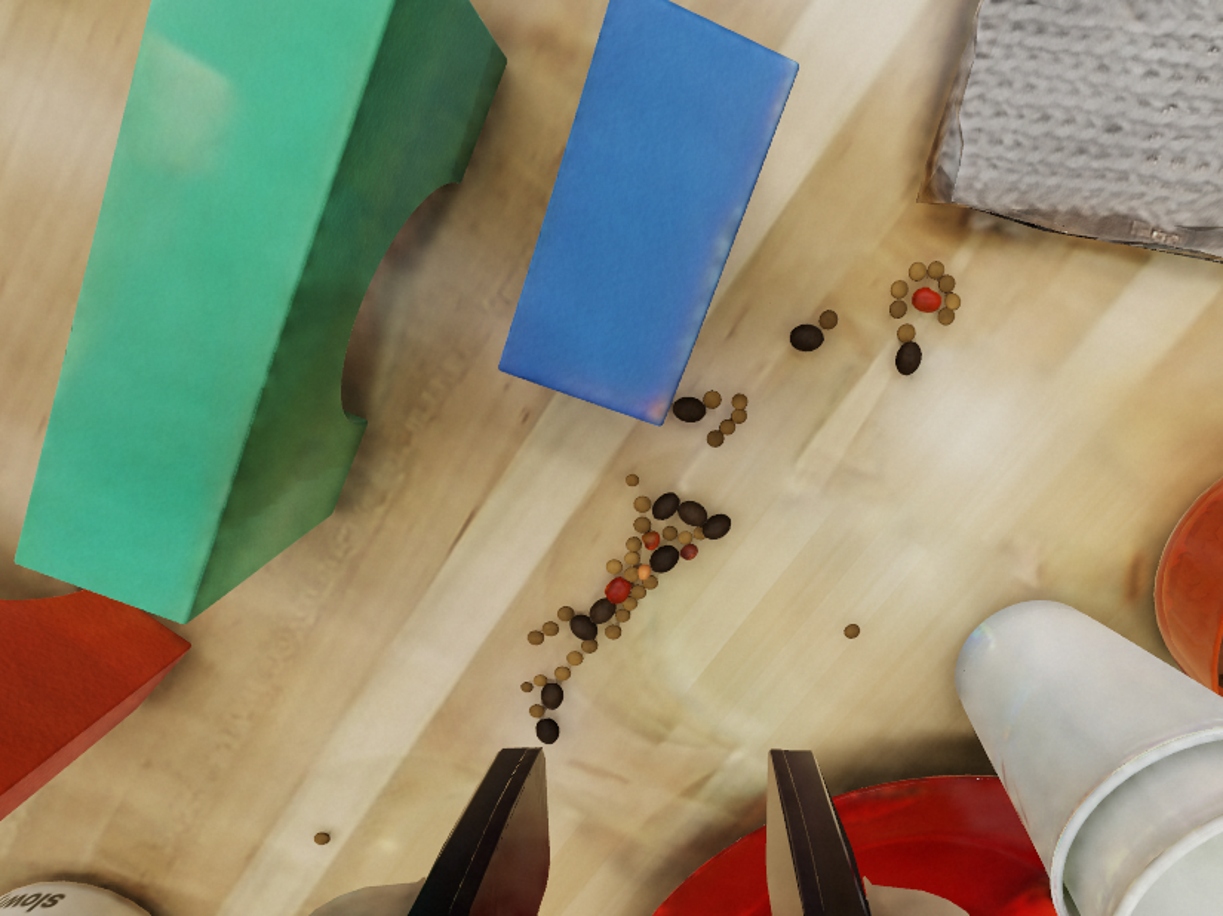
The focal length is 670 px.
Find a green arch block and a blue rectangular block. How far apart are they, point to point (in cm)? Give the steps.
Green arch block: at (151, 455), depth ≈ 14.0 cm
Blue rectangular block: at (641, 108), depth ≈ 12.5 cm
Offset across the image ≈ 12.2 cm
Depth offset = 14.0 − 12.5 = 1.5 cm
Distance = √(offset across the image² + depth offset²) = √(12.2² + 1.5²) = 12.3 cm
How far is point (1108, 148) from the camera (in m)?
0.182
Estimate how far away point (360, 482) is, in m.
0.221
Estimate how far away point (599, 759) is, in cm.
25.9
